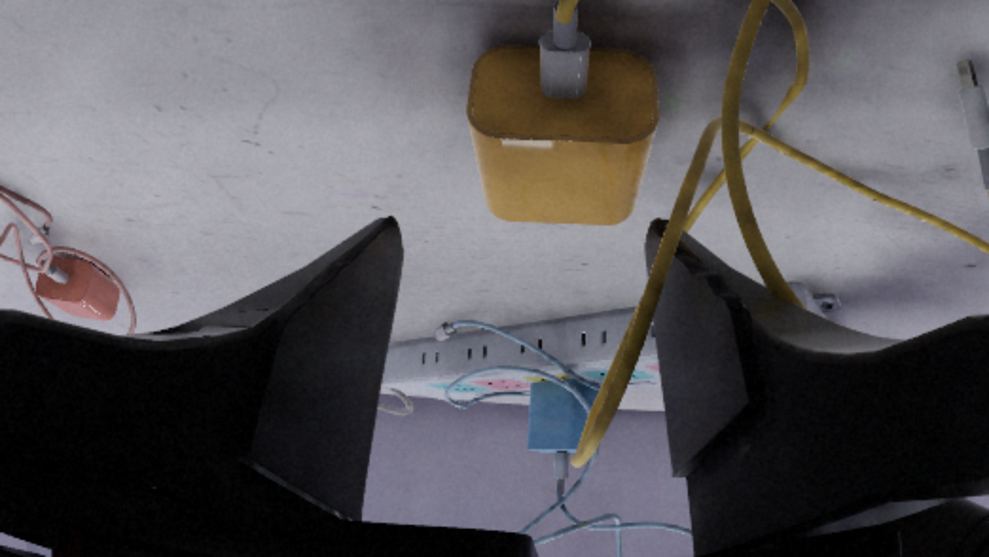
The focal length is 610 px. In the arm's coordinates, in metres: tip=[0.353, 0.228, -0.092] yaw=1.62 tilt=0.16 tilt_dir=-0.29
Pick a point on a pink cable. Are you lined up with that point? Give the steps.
Pink cable: at (4, 192)
Spot straight below the gripper: (524, 181)
Offset right in the image: about -0.247 m
Offset up in the image: about -0.048 m
Image right, in the arm's axes = (cos(yaw), sin(yaw)) = (cos(1.62), sin(1.62)) = (-0.049, 0.999)
Image up, in the arm's axes = (-sin(yaw), cos(yaw)) = (-0.999, -0.049)
Move = offset right * image right + offset up * image up = -0.247 * (-0.049, 0.999) + (-0.048) * (-0.999, -0.049) = (0.060, -0.244) m
Target = tip + move = (0.353, 0.228) + (0.060, -0.244) = (0.413, -0.016) m
Length of the move = sqrt(0.060^2 + (-0.244)^2) = 0.251 m
Lined up (within 0.02 m)? 0.251 >= 0.02, so no
